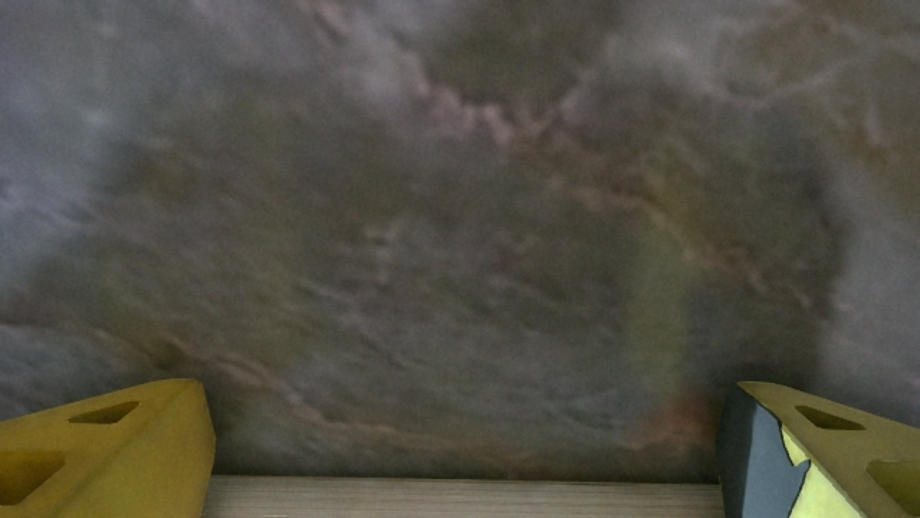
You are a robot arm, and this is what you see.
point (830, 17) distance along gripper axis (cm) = 0.5
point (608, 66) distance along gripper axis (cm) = 0.5
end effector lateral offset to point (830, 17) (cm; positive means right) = 3.6
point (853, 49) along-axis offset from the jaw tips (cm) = 0.5
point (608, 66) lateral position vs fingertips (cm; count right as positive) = 1.5
